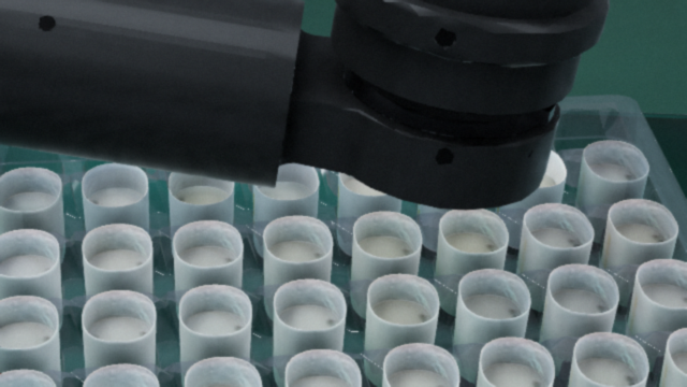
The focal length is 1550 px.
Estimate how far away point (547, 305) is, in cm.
60.1
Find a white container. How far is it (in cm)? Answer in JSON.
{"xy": [116, 320], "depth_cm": 59.2}
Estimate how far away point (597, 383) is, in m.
0.559
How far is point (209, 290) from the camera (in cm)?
59.3
